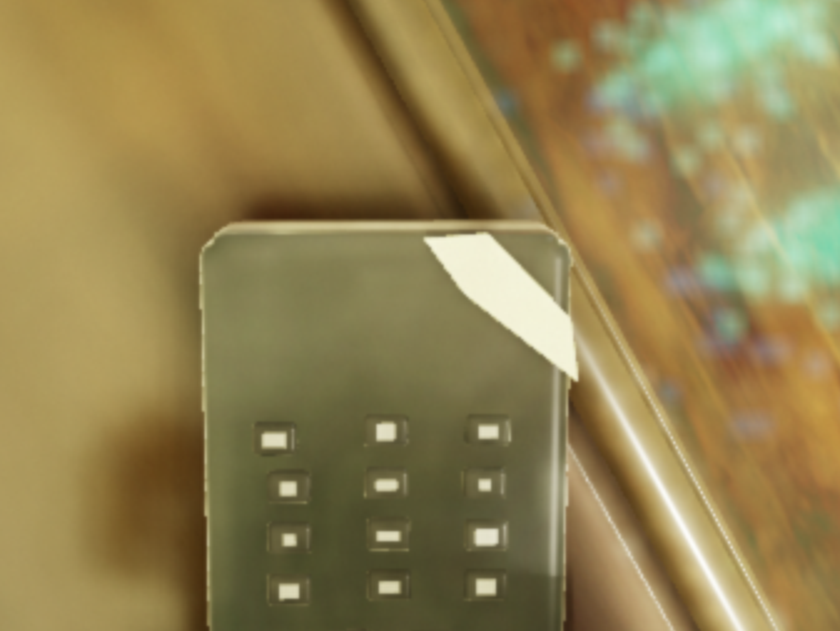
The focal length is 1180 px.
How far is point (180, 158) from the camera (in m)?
0.18
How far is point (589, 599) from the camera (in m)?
0.20
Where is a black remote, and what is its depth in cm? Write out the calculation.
Position in the image: (337, 589)
Opposite edges: (206, 485), (565, 485)
Apparent span = 565 - 206 = 359 px
Physical span ≈ 5.0 cm
Depth = focal length × physical span / apparent span = 1180 × 5.0 / 359 = 16.4 cm
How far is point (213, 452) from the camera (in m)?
0.16
